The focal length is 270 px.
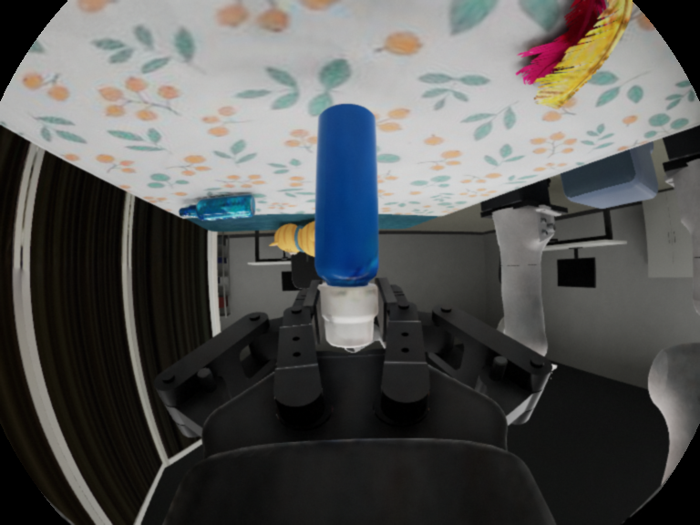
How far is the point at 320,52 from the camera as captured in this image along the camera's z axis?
0.13 m

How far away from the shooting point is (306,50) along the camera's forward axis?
0.421 ft

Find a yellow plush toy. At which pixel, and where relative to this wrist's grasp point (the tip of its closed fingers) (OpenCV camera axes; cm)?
(290, 236), offset (-16.2, -9.1, 55.1)

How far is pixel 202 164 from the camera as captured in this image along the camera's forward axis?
283 millimetres

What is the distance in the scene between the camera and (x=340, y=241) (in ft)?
0.42

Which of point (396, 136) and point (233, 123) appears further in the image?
point (396, 136)

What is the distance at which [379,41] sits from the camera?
0.12 m

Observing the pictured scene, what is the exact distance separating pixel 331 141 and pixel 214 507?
5.71 inches

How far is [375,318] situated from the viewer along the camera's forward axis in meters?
0.99

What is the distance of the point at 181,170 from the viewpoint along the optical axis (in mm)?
289

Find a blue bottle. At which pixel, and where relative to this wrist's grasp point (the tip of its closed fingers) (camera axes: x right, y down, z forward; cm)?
[344, 262], offset (-0.3, -2.1, -2.5)

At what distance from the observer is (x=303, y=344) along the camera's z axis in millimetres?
82

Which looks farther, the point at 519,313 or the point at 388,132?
the point at 519,313

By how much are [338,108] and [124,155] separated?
26.7cm

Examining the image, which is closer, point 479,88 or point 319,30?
point 319,30

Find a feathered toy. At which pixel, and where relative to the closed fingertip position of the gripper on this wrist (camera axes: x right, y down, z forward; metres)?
(561, 91), offset (0.140, -0.134, -0.045)

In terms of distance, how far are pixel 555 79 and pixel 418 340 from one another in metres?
0.17

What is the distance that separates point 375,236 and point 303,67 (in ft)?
0.42

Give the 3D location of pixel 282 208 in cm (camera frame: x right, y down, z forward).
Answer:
(-14.8, -11.8, 55.7)

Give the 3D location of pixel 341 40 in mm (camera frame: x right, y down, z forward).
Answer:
(-5, -134, 121)
